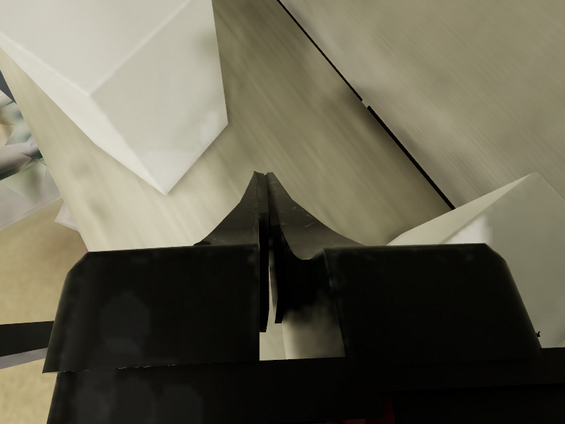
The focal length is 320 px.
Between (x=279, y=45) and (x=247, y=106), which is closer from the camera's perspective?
(x=247, y=106)

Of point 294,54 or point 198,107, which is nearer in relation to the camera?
point 198,107

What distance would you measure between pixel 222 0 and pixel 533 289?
39.2 centimetres

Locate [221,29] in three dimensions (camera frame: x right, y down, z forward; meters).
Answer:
(-0.069, -0.203, 0.348)

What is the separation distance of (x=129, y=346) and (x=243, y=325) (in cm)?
1.1

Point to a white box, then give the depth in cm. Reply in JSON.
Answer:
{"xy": [109, 71], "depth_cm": 15.2}

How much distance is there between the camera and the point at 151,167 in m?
0.237

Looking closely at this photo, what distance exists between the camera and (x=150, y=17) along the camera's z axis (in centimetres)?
16.3

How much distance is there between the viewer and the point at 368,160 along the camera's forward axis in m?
0.318

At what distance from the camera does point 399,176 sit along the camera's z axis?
31.6cm

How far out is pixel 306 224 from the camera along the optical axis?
0.090m

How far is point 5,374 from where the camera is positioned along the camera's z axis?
4.537 feet

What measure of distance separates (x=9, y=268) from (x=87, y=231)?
5.672 feet

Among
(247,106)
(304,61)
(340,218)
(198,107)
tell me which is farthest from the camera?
(304,61)

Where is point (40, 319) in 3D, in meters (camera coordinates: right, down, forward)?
(-1.151, 0.512, 1.458)

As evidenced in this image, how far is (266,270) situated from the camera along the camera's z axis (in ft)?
0.290

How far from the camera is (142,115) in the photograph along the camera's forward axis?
0.630 feet

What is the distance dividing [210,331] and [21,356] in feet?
1.796
